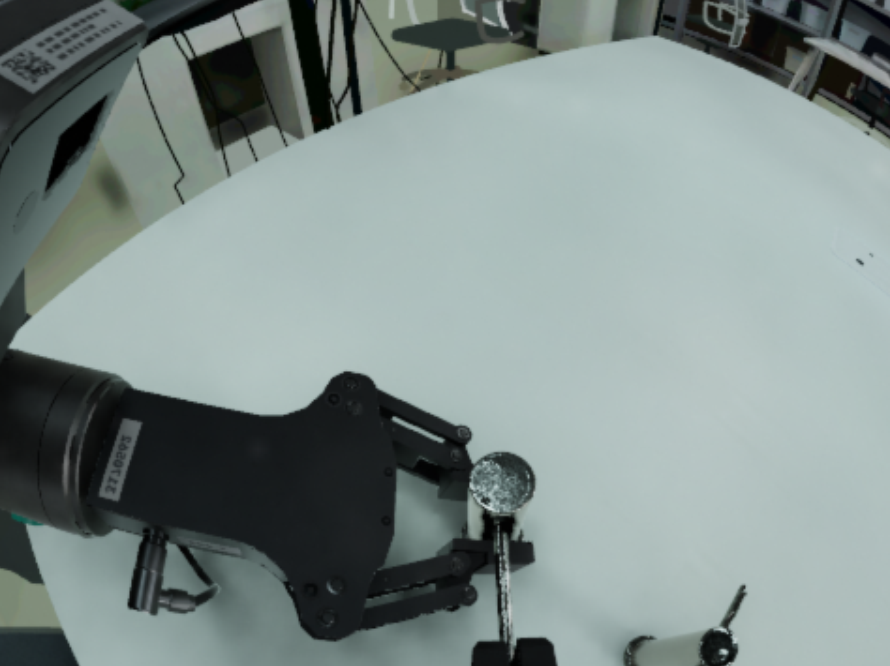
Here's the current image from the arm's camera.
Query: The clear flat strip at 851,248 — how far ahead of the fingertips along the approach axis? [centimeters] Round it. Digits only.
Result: 26
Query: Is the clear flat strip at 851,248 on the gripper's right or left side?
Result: right
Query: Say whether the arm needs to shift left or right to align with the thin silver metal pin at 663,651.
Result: right
